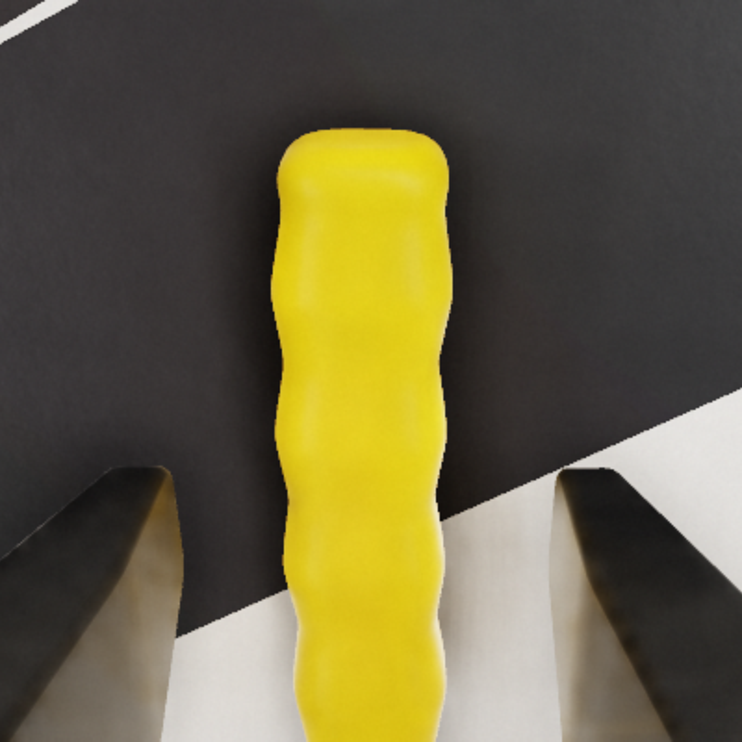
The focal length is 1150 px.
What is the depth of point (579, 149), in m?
0.087
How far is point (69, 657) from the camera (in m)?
0.061
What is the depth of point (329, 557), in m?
0.086
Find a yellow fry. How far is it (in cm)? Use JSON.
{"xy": [370, 537], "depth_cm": 8.6}
